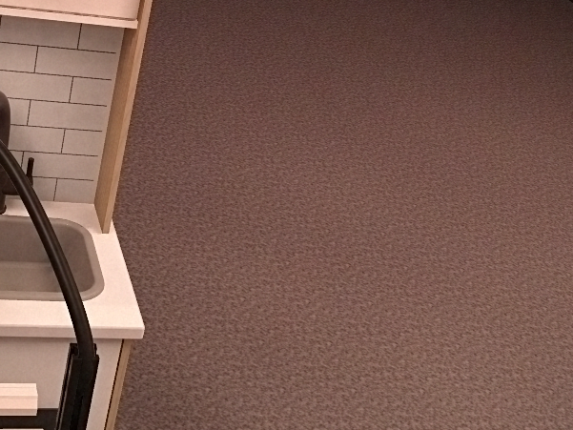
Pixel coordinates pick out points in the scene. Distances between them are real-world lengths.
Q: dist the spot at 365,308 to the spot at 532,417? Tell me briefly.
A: Around 0.45m.
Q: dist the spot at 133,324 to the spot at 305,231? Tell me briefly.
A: Around 1.64m.
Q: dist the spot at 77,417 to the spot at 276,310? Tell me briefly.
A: Around 1.74m.
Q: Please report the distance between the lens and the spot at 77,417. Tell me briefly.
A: 0.86m, roughly.
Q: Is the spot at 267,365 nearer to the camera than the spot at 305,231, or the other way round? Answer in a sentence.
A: The spot at 267,365 is closest.
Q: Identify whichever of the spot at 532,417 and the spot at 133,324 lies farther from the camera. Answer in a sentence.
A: The spot at 532,417, it's more distant.
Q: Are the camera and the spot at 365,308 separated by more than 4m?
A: no
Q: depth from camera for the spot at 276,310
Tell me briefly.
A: Somewhere near 2.59m.
